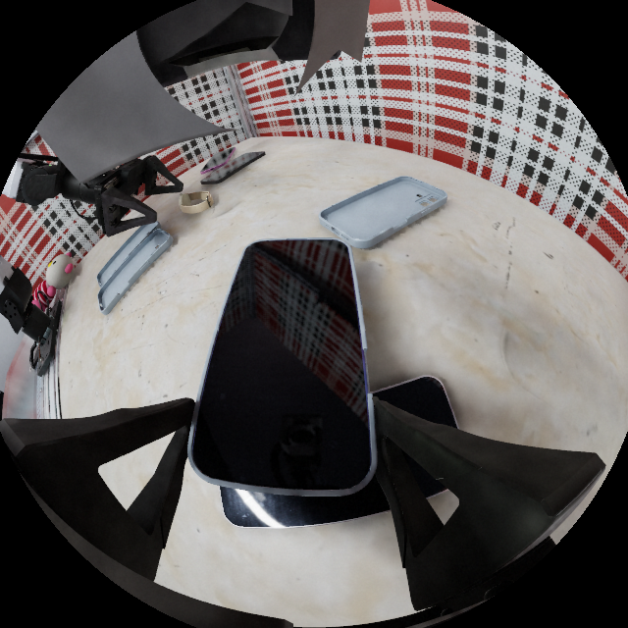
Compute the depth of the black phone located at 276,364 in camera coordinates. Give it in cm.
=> Around 9.7 centimeters
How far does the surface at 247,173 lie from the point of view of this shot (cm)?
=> Around 36.5 centimeters
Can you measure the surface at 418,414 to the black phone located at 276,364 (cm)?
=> Around 8.3 centimeters
